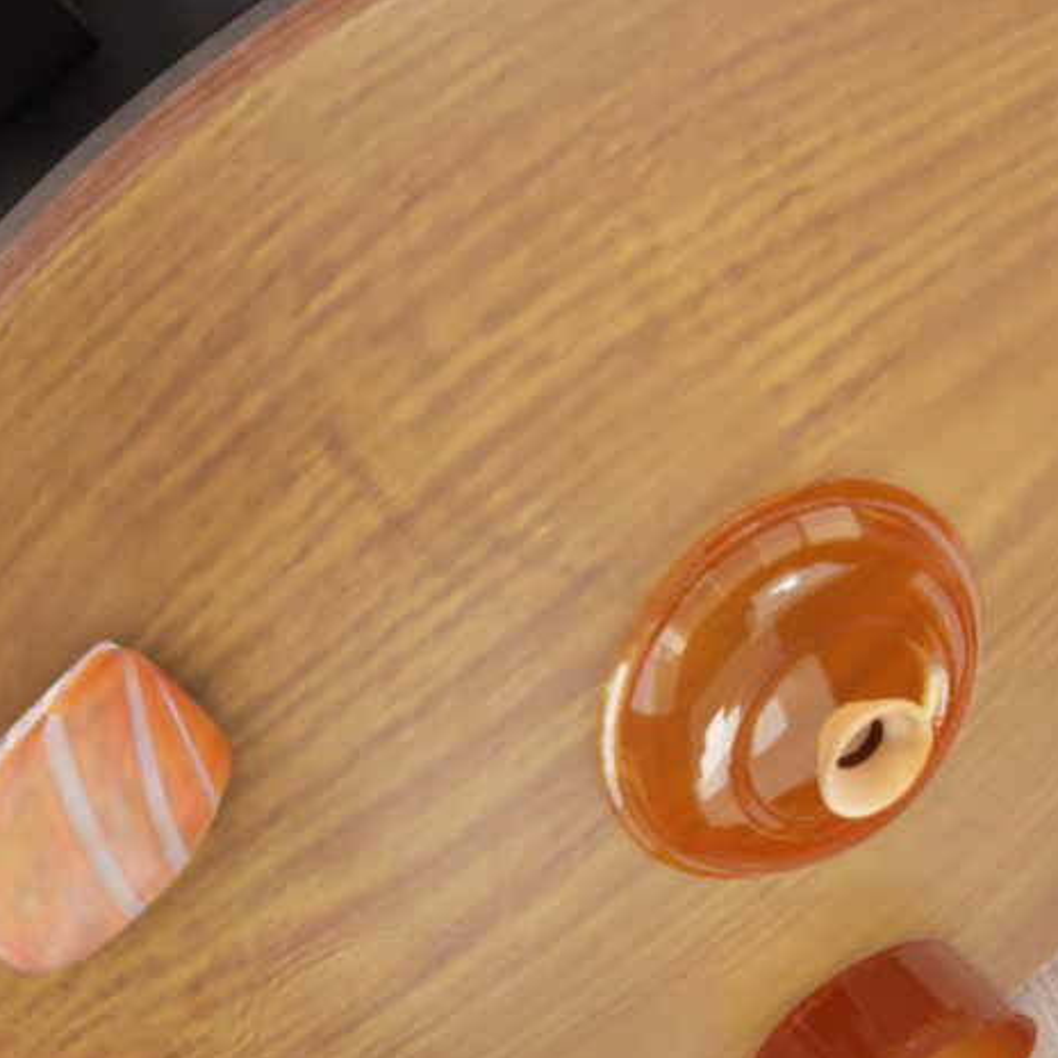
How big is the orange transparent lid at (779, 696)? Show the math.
True span ≈ 8.5 cm
Edge pixels: (635, 841), (950, 525)
Span in pixels = sqrt((950 - 635)^2 + (841 - 525)^2) = 446 px
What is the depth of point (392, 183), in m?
0.097
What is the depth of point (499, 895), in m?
0.155
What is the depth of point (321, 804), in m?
0.134
